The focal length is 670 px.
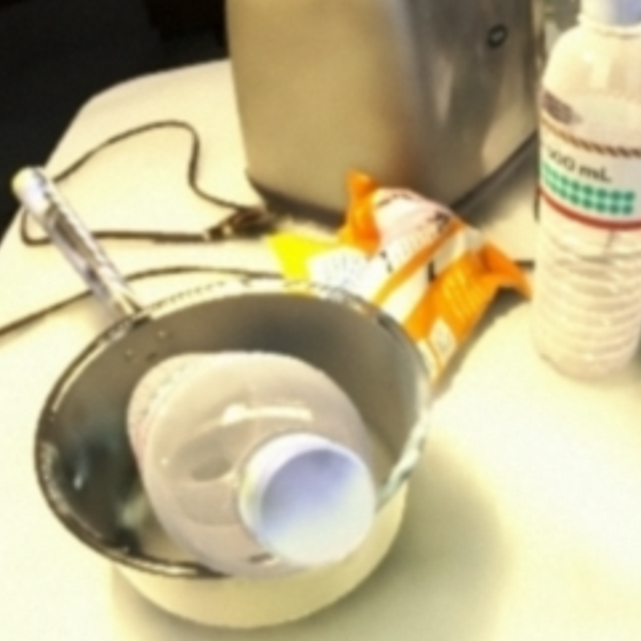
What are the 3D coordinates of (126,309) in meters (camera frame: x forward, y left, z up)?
(0.302, 0.090, 0.005)

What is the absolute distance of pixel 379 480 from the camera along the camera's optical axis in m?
0.299

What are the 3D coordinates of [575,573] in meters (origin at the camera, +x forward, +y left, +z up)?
(0.258, -0.112, -0.105)

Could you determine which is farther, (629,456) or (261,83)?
(261,83)

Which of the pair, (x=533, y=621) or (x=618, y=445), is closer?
(x=533, y=621)

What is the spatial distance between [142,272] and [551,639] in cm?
34.8

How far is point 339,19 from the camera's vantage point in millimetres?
359

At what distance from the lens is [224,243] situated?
48.0 centimetres

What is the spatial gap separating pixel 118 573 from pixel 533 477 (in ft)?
0.652

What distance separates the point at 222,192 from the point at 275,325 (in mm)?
258

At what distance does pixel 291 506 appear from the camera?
131mm

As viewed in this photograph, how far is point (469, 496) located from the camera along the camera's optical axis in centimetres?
29.6

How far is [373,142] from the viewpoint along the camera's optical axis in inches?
15.58

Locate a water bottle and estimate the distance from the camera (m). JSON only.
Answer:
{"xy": [607, 206], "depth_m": 0.265}

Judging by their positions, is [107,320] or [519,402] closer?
[519,402]

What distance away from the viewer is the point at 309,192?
45.1 centimetres

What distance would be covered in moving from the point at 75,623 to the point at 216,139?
0.477 meters

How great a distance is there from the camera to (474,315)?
1.204ft
